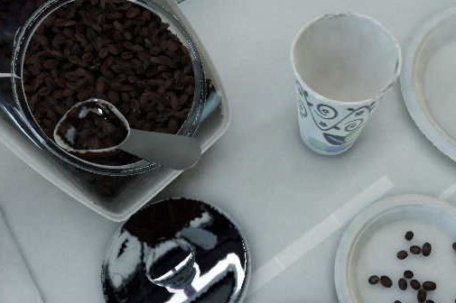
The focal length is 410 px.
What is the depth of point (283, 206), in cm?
39.9
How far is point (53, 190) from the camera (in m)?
0.399
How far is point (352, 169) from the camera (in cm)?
41.4
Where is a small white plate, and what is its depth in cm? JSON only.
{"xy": [381, 238], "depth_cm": 38.7}
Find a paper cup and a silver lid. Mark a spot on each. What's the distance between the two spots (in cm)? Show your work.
Paper cup: pixel (359, 71), depth ≈ 38.4 cm
Silver lid: pixel (194, 283), depth ≈ 35.0 cm
Offset in the image plane ≈ 24.1 cm
Depth offset = 38.4 − 35.0 = 3.4 cm
Distance = √(offset in the image plane² + depth offset²) = √(24.1² + 3.4²) = 24.3 cm
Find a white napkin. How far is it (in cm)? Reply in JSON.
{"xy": [23, 295], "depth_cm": 36.2}
